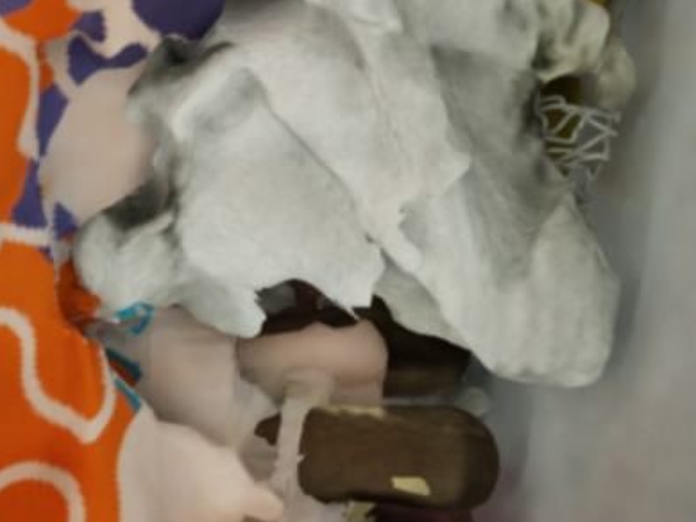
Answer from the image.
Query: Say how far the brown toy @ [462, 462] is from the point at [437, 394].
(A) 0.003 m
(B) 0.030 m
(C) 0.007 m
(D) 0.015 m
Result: (B)
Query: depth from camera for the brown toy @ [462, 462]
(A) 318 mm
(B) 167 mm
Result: (A)
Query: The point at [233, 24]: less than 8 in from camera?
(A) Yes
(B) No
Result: (B)
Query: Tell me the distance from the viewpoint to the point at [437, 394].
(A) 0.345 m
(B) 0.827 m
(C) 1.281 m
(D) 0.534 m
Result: (A)
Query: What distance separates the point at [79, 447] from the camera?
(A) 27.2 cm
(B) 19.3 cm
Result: (A)
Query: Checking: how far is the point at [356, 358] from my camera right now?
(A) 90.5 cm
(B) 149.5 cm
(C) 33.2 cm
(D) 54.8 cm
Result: (C)
